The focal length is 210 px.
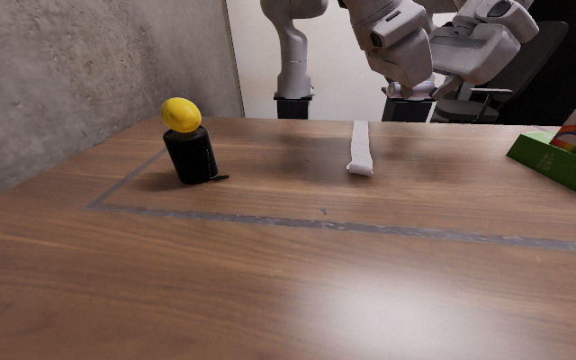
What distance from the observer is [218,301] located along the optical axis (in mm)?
241

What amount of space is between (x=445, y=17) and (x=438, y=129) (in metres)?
0.920

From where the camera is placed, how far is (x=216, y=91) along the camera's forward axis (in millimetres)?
1245

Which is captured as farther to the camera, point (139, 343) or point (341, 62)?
point (341, 62)

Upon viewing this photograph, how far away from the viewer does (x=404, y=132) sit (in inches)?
23.81

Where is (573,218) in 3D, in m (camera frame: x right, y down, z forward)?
(0.450, 0.060, 0.327)

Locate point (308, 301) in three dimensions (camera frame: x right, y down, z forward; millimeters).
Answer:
(23, 139, 238)

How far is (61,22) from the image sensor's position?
0.502 meters

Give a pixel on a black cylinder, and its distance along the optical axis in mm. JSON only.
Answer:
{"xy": [193, 160], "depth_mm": 395}

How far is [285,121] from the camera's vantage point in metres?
0.702

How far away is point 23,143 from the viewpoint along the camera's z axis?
0.451 m

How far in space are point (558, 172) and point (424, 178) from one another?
24.0 centimetres

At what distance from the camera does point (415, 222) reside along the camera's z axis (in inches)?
12.93

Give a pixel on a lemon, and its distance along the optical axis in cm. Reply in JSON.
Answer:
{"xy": [187, 116], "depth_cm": 35.3}

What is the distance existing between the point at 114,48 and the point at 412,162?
901mm

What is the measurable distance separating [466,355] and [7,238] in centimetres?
62.6

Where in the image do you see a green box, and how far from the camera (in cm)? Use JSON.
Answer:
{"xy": [534, 157], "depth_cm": 43.1}

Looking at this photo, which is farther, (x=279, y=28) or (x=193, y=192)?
(x=279, y=28)

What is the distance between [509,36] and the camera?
312mm

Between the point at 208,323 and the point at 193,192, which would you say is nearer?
the point at 208,323

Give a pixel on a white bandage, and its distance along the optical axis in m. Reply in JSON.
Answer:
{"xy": [360, 141], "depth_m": 0.564}
